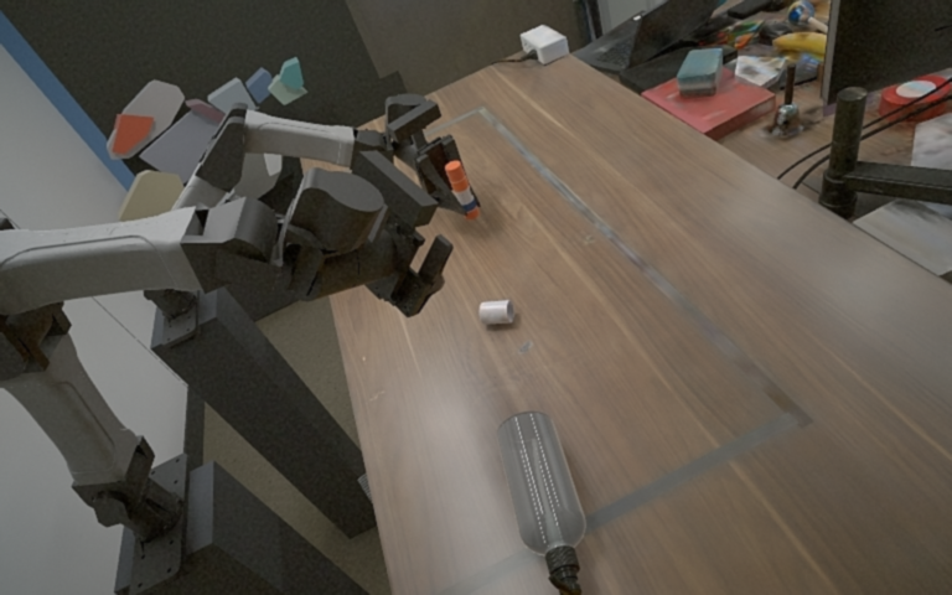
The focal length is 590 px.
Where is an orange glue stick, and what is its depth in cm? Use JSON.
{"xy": [465, 190], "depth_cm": 99.2}
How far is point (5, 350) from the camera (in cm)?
54.0
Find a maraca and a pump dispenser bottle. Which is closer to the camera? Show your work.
Maraca: at (797, 15), depth ≈ 133.2 cm
Pump dispenser bottle: at (533, 443), depth ≈ 64.7 cm
Depths: 64.7 < 133.2
Closer: pump dispenser bottle
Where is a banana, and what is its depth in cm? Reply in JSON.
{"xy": [797, 39], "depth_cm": 128.0}
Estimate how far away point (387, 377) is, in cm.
88.8
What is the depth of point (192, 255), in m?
0.510
